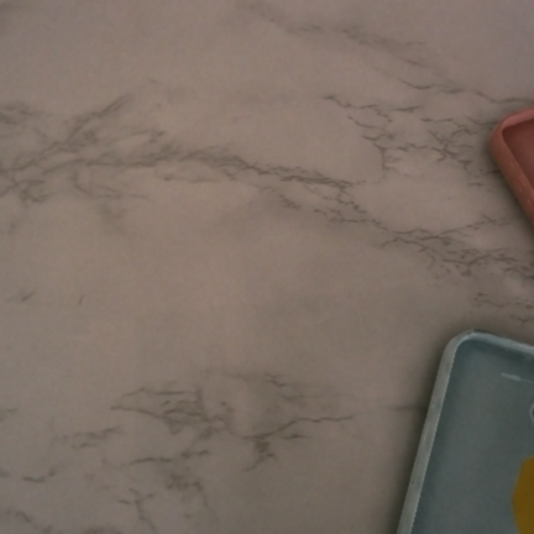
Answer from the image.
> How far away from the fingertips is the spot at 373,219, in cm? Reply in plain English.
About 17.2 cm.
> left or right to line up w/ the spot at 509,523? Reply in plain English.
Right, as far as I can tell.
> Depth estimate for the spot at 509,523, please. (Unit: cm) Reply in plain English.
About 19.3 cm.
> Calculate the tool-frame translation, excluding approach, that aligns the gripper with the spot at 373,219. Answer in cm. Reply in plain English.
Shift 5.6 cm to the right and 1.3 cm down.
